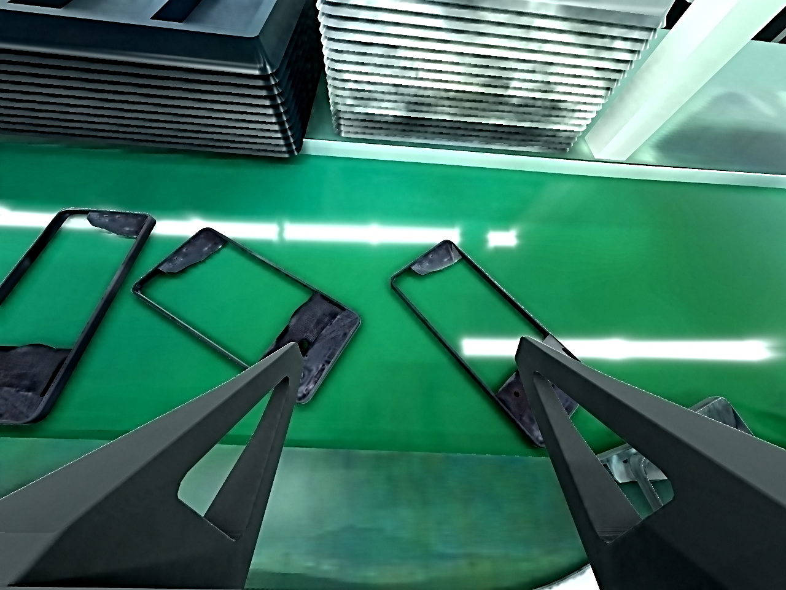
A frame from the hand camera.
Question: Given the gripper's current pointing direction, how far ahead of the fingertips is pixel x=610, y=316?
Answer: 10.0 cm

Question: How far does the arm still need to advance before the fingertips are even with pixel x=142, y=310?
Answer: 7.1 cm

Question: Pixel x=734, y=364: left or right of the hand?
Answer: right

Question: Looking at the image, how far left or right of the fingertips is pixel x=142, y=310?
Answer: left: 20.5 cm

